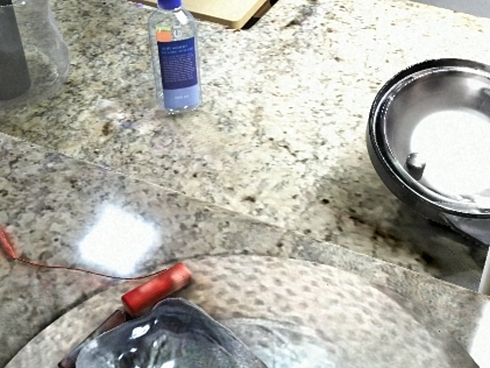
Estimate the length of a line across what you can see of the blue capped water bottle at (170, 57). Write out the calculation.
Physical size ≈ 6.3 cm
Opposite edges: (151, 60), (198, 54)
Size in the image = √((198 − 151)² + (60 − 54)²) = 47 px
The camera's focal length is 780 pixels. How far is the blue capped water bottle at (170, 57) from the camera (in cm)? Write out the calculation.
Distance from the camera = focal length × physical size ÷ size in the image = 780 × 6.3 ÷ 47 = 104.6 cm
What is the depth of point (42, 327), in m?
0.665
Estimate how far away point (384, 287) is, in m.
0.707
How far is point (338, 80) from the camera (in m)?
1.155
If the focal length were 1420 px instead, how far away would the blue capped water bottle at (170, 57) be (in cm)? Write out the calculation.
Distance from the camera = focal length × physical size ÷ size in the image = 1420 × 6.3 ÷ 47 = 190.3 cm
